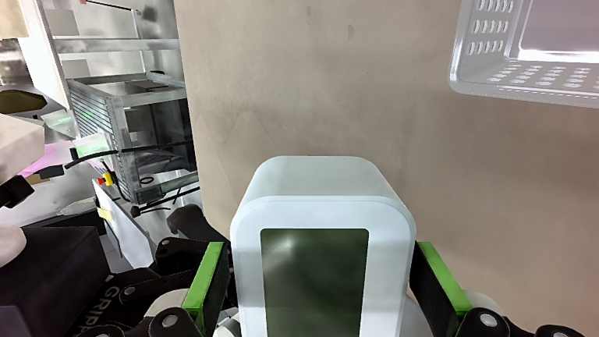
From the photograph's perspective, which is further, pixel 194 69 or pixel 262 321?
pixel 194 69

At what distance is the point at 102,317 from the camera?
0.163m

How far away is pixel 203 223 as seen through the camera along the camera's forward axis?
1840 mm

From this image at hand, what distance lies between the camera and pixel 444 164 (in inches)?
10.92

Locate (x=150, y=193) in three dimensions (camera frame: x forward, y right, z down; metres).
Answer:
(1.744, -0.856, 0.145)

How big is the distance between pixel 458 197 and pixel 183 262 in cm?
23.9

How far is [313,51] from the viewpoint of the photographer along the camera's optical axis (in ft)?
1.126

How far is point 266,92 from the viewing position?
42.1 centimetres

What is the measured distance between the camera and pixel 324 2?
31.5cm

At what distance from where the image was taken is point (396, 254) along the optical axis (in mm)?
119

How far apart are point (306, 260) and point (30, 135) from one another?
5.54 inches

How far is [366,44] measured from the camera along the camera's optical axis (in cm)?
29.6

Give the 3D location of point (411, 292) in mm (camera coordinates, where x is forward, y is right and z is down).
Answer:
(347, 128, 142)

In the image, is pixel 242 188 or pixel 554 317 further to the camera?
pixel 242 188

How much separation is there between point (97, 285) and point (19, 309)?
0.163 ft

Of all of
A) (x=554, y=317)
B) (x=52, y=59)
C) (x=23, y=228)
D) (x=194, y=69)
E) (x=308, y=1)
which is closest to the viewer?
(x=23, y=228)

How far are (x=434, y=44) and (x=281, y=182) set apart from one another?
0.208 metres
